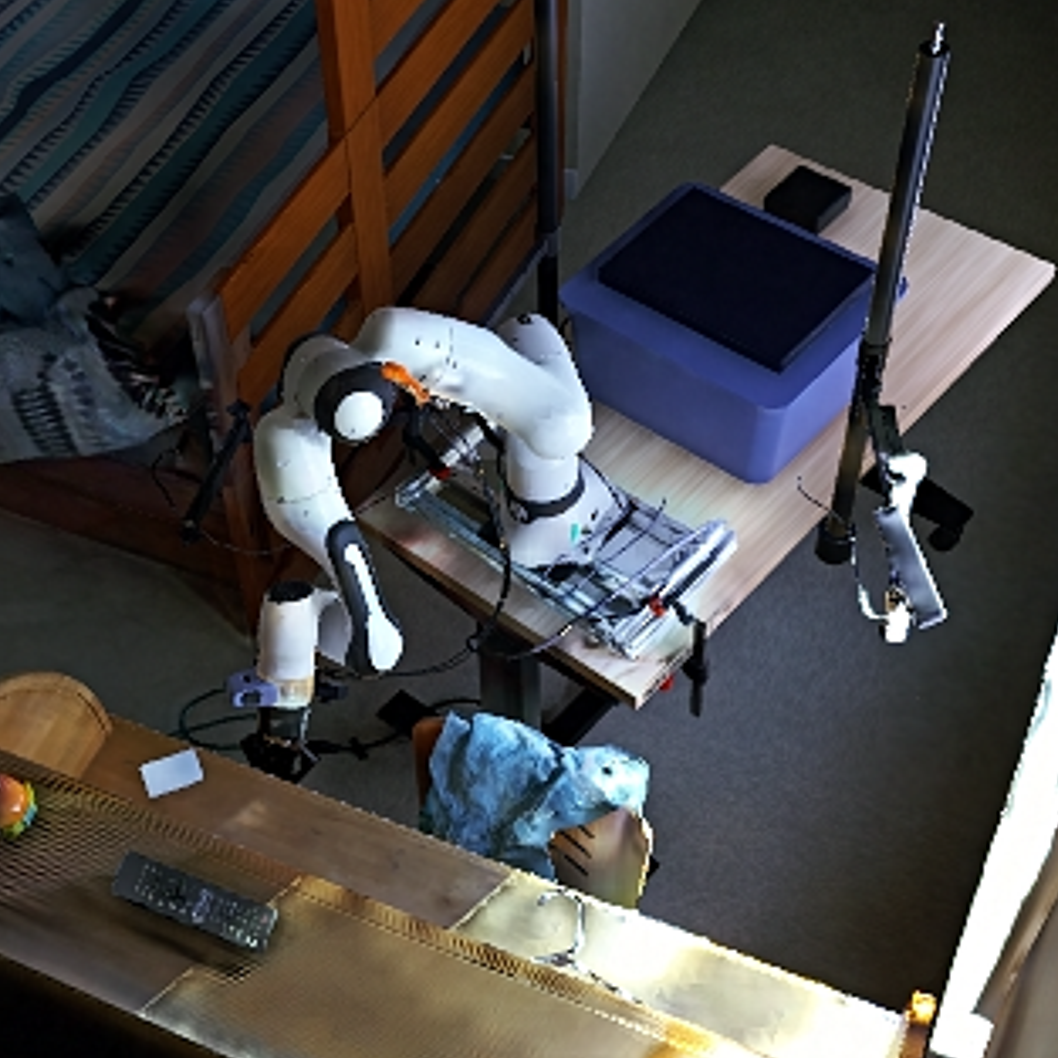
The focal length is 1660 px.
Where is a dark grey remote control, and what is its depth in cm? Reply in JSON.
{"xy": [163, 900], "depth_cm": 186.2}
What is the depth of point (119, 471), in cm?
341.0
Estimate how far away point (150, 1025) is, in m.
1.815
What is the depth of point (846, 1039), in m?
2.143
